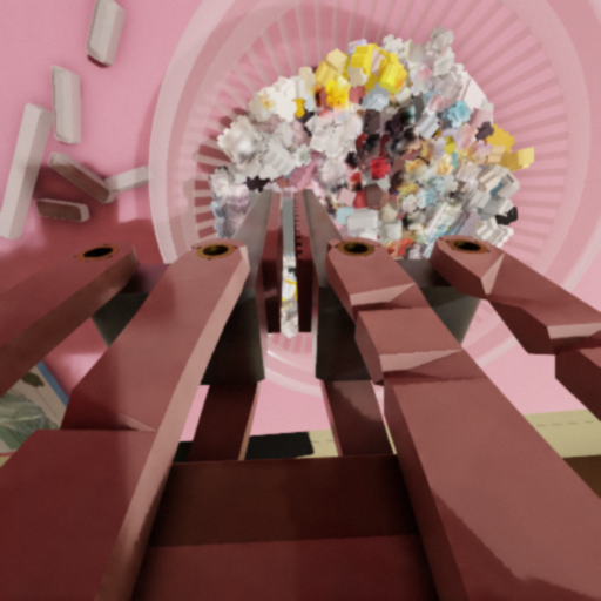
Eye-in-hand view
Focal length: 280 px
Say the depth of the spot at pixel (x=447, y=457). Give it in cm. 1.8 centimetres
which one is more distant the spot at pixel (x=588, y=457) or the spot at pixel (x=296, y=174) the spot at pixel (x=588, y=457)
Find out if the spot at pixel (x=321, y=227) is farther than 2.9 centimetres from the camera yes
